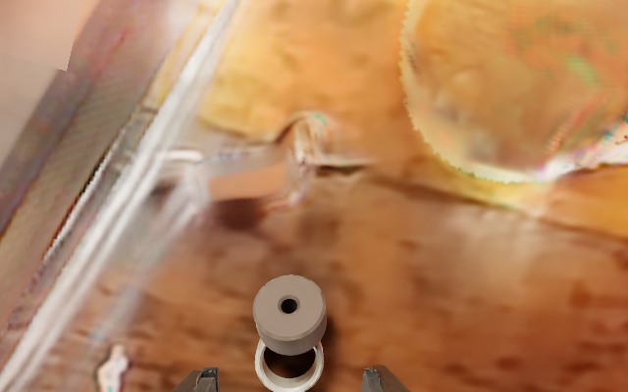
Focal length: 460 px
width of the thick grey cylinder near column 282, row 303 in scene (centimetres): 1.7
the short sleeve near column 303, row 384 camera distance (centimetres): 11.9
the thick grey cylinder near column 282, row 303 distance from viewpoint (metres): 0.113
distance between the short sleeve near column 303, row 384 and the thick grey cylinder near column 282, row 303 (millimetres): 24
